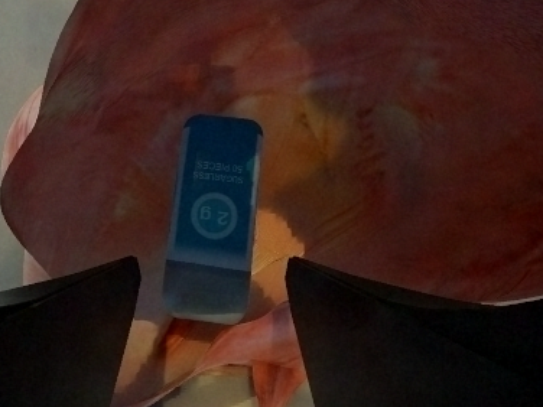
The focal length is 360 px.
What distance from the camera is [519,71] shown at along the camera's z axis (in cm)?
15.7

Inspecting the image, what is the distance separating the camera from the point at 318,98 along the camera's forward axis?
242 millimetres

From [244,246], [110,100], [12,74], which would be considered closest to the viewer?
[110,100]

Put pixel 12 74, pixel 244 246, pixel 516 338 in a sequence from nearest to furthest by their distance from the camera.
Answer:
pixel 516 338, pixel 244 246, pixel 12 74

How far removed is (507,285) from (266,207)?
120 millimetres

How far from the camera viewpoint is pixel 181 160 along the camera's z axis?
0.161 meters

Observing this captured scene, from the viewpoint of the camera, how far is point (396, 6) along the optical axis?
182 millimetres

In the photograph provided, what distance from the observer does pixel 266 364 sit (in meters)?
0.185

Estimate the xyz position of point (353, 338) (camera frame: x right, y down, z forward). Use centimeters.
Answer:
(1.5, 2.6, 7.2)

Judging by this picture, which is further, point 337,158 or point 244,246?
point 337,158

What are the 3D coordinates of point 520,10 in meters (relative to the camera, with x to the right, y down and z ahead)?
(0.072, -0.057, 0.119)

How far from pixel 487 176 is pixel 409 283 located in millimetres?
71

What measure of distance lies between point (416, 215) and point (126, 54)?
19.5cm

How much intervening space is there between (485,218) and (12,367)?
0.209 meters

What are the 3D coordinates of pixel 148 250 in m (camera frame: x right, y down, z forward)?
(-0.075, 0.028, 0.205)

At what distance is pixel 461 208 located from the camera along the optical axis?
0.702ft

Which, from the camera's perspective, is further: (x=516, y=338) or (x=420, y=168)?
(x=420, y=168)

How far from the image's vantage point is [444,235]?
0.716 ft

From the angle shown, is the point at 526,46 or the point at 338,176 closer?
the point at 526,46

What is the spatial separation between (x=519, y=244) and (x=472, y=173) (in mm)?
51

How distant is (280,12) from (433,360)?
0.175 m

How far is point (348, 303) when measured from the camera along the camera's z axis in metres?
0.073

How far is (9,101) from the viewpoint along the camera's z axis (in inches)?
7.85
